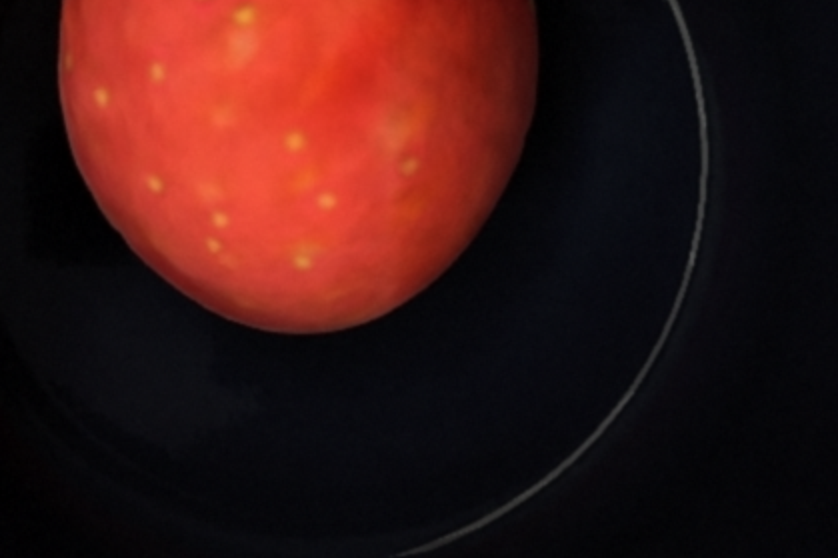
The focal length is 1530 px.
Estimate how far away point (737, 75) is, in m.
0.17
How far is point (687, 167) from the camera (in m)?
0.18
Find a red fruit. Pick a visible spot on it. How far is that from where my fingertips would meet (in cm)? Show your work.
Where the fingertips would meet: pixel (393, 526), depth ≈ 7.1 cm
Red fruit: pixel (347, 33), depth ≈ 12.9 cm
Forward = object depth - fingertip depth = 12.9 - 7.1 = 5.8 cm
Right of the fingertips ≈ 0.4 cm
Down from the fingertips ≈ -3.1 cm
Total distance = √(forward² + right² + down²) = √(5.8² + 0.4² + (-3.1)²) = 6.6 cm
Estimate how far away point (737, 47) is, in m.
0.17
